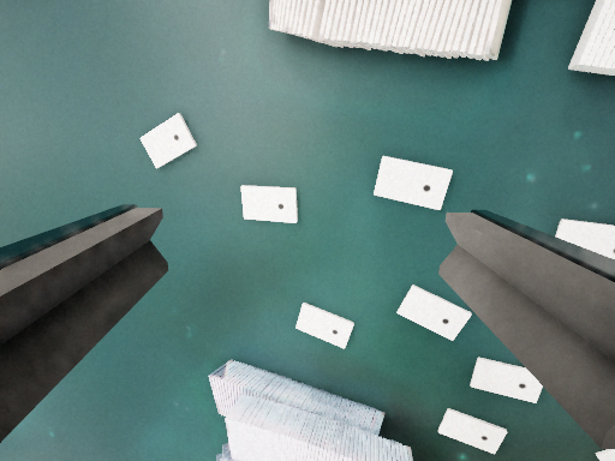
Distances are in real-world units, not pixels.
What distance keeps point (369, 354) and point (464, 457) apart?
0.310ft

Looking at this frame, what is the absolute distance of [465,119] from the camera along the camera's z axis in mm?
165

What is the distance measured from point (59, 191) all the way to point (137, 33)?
0.451ft

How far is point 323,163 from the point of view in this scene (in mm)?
194

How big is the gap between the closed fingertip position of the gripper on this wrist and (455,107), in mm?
102

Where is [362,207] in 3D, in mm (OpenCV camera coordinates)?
(30, -13, 196)

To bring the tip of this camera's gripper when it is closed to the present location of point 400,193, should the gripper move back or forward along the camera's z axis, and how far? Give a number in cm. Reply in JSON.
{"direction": "forward", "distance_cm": 6.5}

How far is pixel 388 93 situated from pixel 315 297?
0.127m

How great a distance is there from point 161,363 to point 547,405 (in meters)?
0.277

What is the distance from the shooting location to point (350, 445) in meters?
0.209

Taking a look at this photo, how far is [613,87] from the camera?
145 mm

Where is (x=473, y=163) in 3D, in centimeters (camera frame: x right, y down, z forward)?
(8.1, -3.2, 17.1)

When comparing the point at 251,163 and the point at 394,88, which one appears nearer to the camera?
the point at 394,88

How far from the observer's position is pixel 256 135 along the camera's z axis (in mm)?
200

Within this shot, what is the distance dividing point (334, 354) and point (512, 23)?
0.204m

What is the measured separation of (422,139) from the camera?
0.174 metres

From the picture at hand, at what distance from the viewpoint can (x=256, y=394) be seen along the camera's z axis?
0.243m

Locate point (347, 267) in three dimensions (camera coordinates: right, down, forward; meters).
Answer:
(0.024, 0.022, 0.211)

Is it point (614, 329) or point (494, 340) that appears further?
point (494, 340)

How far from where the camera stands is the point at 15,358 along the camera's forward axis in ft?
0.175

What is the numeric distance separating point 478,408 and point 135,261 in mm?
220

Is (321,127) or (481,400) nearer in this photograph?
(321,127)

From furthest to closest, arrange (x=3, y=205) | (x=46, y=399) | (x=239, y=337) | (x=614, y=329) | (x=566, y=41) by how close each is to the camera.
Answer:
(x=46, y=399), (x=3, y=205), (x=239, y=337), (x=566, y=41), (x=614, y=329)

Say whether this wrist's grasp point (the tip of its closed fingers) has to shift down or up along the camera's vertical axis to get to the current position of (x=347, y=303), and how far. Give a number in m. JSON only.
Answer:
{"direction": "down", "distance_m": 0.046}

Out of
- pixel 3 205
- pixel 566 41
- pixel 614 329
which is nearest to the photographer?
pixel 614 329

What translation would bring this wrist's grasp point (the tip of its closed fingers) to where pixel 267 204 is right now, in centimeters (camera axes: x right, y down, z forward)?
(-2.3, -1.4, 9.1)

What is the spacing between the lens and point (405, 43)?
0.144 m
